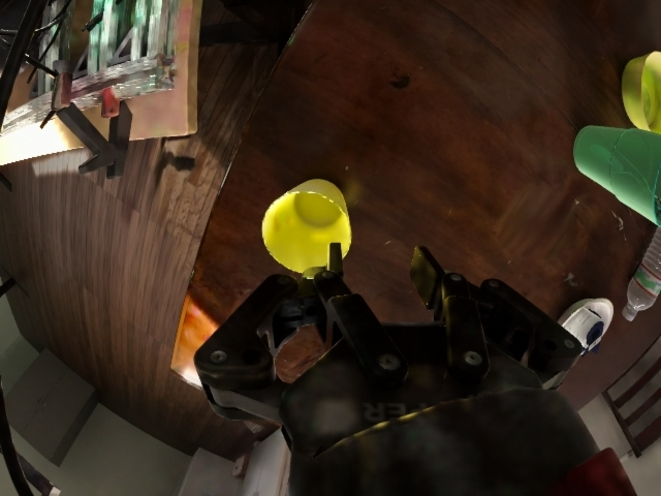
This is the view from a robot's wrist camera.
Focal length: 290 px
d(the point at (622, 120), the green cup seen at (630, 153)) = 149 millimeters
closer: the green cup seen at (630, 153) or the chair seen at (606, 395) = The green cup
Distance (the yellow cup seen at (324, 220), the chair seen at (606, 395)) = 1318 millimeters
